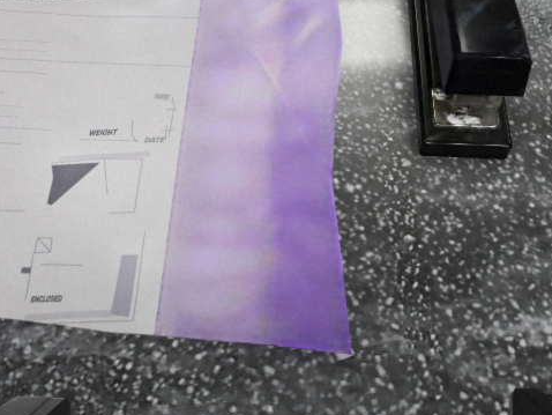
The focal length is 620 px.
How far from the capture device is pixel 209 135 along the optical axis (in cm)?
26.4

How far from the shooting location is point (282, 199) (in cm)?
24.9

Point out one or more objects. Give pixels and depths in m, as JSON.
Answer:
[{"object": "black stapler", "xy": [470, 69], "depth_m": 0.215}]

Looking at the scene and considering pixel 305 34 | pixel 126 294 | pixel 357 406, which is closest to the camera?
pixel 357 406

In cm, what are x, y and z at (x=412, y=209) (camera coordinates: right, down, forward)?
(5.4, 0.1, 24.7)

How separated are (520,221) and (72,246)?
0.173 metres

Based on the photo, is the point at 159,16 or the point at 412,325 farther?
the point at 159,16

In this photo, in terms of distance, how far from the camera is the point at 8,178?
256 mm

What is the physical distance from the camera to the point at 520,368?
21.5 centimetres

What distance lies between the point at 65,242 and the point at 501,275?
165mm

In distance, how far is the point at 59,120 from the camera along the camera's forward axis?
27.0 centimetres

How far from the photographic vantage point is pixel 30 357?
22.2cm

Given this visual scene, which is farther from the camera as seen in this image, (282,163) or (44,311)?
(282,163)

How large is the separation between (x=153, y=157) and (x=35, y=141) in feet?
0.169

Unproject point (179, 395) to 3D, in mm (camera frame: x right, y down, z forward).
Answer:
(-32, 62, 214)

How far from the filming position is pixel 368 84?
280 mm

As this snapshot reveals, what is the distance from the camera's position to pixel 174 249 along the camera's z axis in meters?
0.239

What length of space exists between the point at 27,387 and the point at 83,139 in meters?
0.101
